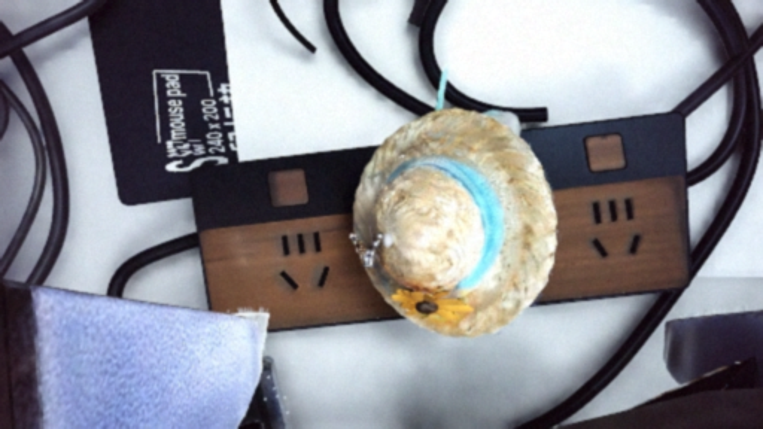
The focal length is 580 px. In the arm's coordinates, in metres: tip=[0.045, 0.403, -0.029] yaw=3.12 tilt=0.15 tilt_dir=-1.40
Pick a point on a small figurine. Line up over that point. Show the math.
Small figurine: at (447, 239)
Going straight down, the gripper lands at: (440, 307)
Offset right in the picture ~ 0.001 m
Offset up in the picture ~ 0.022 m
Picture right, in the arm's axes = (cos(yaw), sin(yaw)) = (cos(3.12), sin(3.12)) = (-1.000, 0.022)
Picture up, in the arm's axes = (-sin(yaw), cos(yaw)) = (-0.022, -1.000)
Move = offset right * picture right + offset up * picture up = 0.001 * (-1.000, 0.022) + 0.022 * (-0.022, -1.000) = (-0.001, -0.022) m
Target = tip + move = (0.045, 0.403) + (-0.001, -0.022) = (0.044, 0.381) m
Distance to move = sqrt((-0.001)**2 + (-0.022)**2) = 0.022 m
Lined up before the move (within 0.02 m)? 0.022 >= 0.02, so no
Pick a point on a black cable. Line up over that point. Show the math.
Black cable: at (751, 78)
Going straight down, the gripper lands at: (440, 307)
Offset right in the picture ~ 0.141 m
Offset up in the picture ~ 0.093 m
Picture right, in the arm's axes = (cos(yaw), sin(yaw)) = (cos(3.12), sin(3.12)) = (-1.000, 0.022)
Picture up, in the arm's axes = (-sin(yaw), cos(yaw)) = (-0.022, -1.000)
Move = offset right * picture right + offset up * picture up = 0.141 * (-1.000, 0.022) + 0.093 * (-0.022, -1.000) = (-0.143, -0.090) m
Target = tip + move = (0.045, 0.403) + (-0.143, -0.090) = (-0.098, 0.313) m
Distance to move = sqrt((-0.143)**2 + (-0.090)**2) = 0.169 m
Lined up before the move (within 0.02 m)? 0.169 >= 0.02, so no
